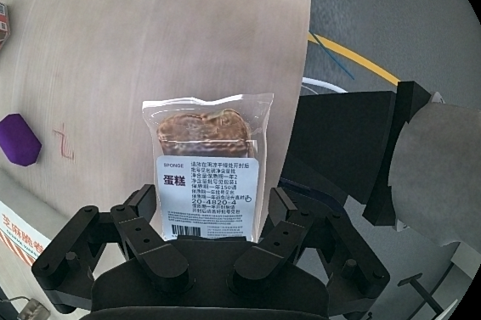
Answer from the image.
### Where is the purple toy block at pixel 27,145 relative to my fingertips, in my own frame? (Unit: cm) Tell me briefly.
20.5cm left, 3.5cm up and 1.2cm forward in the hand's frame.

### offset fingertips→the spot at pixel 370,131, gripper frame, all three axes
(Unit: cm) Tell me briefly.
Should be 19.6cm right, 4.4cm up and 6.1cm forward.

### Give me the side offset to the spot at pixel 335,154, measured from the fingertips. (Unit: cm) Tell me briefly.
Roughly 18.7cm right for the spot at pixel 335,154.

